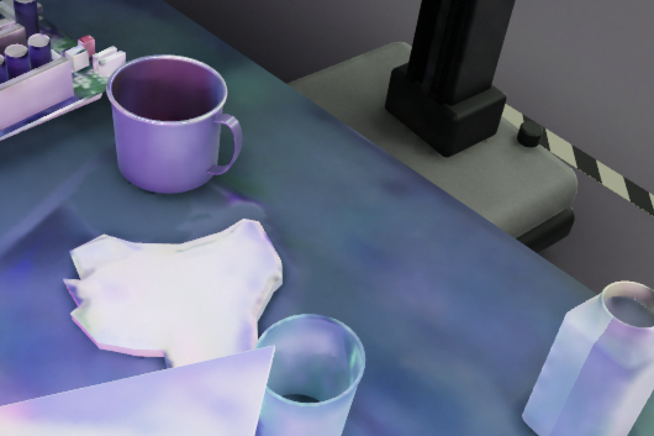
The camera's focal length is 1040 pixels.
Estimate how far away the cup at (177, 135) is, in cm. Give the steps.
Actual size ≈ 10.1 cm
Edges: (165, 54), (186, 191)
Apparent size = √((186 - 165)² + (191 - 54)²) = 139 px
Distance = focal length × actual size / apparent size = 1040 × 10.1 / 139 = 75.6 cm
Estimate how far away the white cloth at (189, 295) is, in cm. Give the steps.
Actual size ≈ 13.2 cm
Edges: (75, 308), (279, 285)
Apparent size = √((279 - 75)² + (308 - 285)²) = 205 px
Distance = focal length × actual size / apparent size = 1040 × 13.2 / 205 = 67.0 cm
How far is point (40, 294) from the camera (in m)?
0.67
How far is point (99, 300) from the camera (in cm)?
65.6
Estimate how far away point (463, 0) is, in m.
1.52
